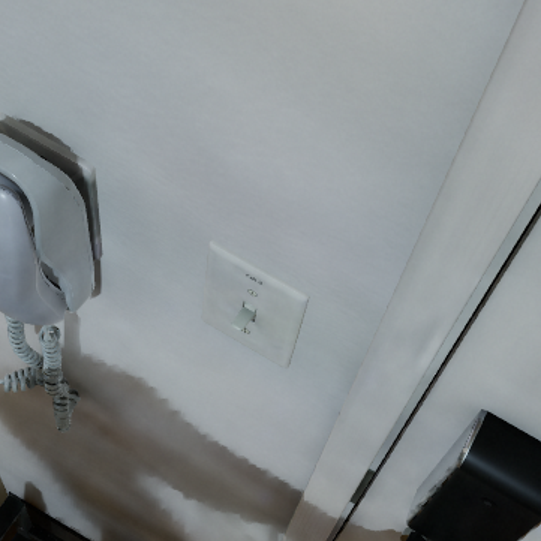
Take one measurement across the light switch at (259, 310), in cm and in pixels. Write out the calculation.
True size ~ 7.1 cm
Edge pixels: (205, 279), (299, 333)
Size in pixels = sqrt((299 - 205)**2 + (333 - 279)**2) = 108 px
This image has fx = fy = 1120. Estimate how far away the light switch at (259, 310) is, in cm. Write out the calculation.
Depth = focal length * true size / size in pixels = 1120 * 7.1 / 108 = 73.6 cm
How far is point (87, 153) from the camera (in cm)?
68.6
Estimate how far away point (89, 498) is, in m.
1.479
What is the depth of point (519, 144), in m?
0.468
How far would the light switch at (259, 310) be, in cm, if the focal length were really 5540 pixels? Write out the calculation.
Depth = focal length * true size / size in pixels = 5540 * 7.1 / 108 = 364.2 cm
